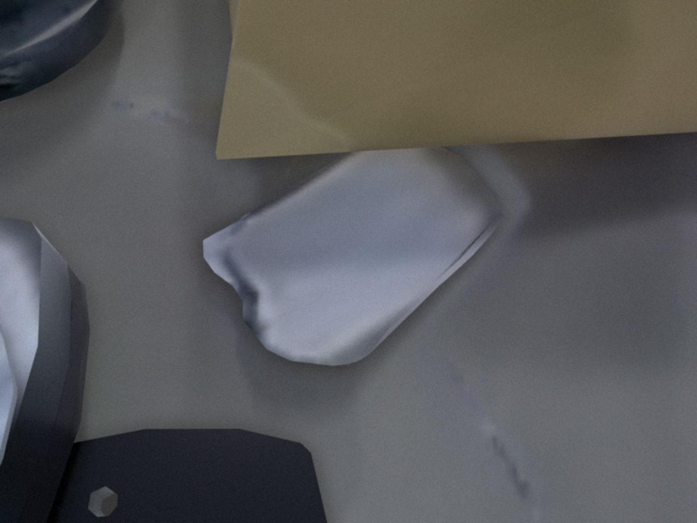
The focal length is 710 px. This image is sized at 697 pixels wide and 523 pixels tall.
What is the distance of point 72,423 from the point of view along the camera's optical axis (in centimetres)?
10.4

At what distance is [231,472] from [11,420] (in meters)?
0.036

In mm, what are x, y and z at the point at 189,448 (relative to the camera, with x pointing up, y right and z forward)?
(-30, -25, 113)

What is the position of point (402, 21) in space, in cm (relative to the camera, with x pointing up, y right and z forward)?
(4.1, 0.9, 12.2)

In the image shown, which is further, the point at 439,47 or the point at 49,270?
the point at 439,47

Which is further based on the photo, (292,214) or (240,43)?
(292,214)

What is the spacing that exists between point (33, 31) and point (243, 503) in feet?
0.306

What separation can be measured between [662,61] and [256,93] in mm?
84

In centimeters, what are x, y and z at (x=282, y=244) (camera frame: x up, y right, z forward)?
(0.3, -1.3, 14.0)

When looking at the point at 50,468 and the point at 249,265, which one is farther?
the point at 249,265

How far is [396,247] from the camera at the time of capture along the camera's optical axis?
0.146 m

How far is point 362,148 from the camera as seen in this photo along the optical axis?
0.481ft

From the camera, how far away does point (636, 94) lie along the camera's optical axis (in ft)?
0.499

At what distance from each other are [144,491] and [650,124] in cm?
13.0

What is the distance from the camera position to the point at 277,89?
12.8 centimetres

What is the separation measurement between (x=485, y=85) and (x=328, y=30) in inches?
1.46

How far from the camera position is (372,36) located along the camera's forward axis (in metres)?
0.123

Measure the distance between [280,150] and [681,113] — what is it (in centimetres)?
9.1

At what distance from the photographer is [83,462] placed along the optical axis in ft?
0.358

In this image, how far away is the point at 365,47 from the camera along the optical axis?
0.125 meters

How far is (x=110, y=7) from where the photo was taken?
0.469ft
